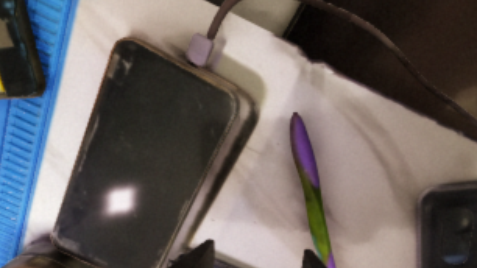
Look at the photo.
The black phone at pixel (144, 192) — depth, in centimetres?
16.3 centimetres.
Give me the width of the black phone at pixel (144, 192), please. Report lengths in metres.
0.076 metres.
